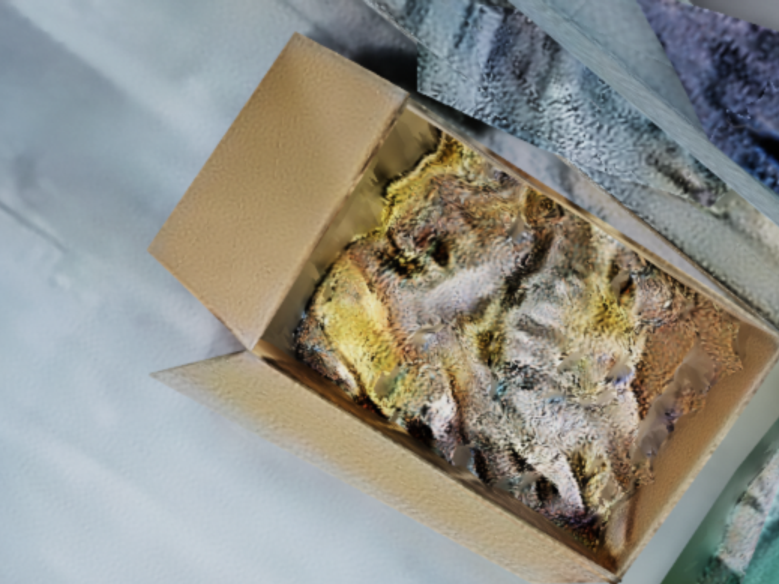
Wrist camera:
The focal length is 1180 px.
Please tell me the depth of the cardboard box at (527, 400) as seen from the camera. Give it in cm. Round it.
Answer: Approx. 109 cm.
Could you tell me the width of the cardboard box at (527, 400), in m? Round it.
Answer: Approx. 0.32 m.
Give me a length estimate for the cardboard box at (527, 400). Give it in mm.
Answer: Approx. 540 mm.
